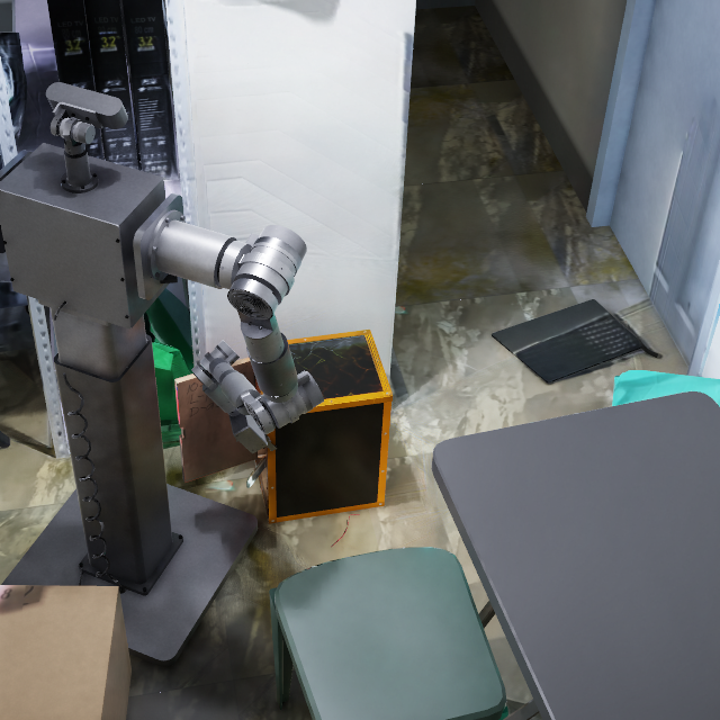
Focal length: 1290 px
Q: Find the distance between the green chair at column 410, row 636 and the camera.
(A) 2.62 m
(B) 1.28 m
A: (A) 2.62 m
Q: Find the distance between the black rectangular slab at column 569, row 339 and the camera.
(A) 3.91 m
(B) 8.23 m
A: (A) 3.91 m
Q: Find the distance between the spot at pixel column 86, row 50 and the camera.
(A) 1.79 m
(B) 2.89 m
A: (B) 2.89 m
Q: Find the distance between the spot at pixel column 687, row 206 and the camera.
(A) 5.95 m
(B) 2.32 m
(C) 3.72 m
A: (C) 3.72 m
